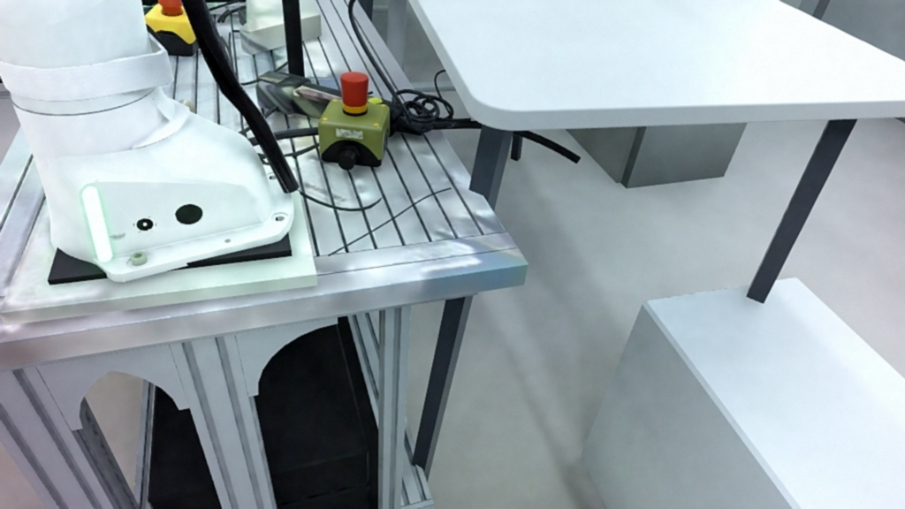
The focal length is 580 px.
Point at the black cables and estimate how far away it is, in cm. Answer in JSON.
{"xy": [408, 119], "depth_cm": 69.3}
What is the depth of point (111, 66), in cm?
44.9
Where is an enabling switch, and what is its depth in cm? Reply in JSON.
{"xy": [315, 96], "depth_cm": 79.5}
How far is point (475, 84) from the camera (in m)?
0.586
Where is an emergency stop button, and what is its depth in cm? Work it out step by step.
Position in the image: (342, 124)
Edges: (353, 71), (353, 165)
Apparent size = 165 - 71 = 94 px
Physical size ~ 11.3 cm
Depth = focal length * physical size / apparent size = 580 * 11.3 / 94 = 69.7 cm
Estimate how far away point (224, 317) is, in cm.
53.3
